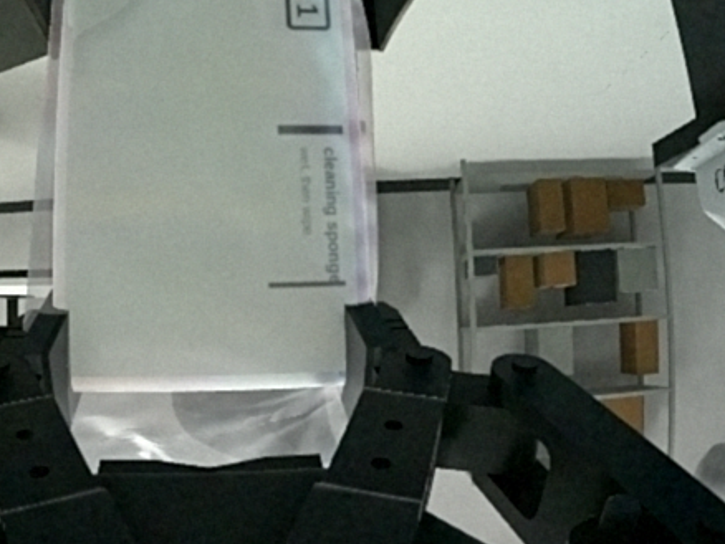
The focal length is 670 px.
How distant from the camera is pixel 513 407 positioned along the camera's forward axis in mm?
109

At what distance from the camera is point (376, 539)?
2.50 inches

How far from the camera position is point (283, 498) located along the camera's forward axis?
0.081m

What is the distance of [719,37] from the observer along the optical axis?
53.2 centimetres
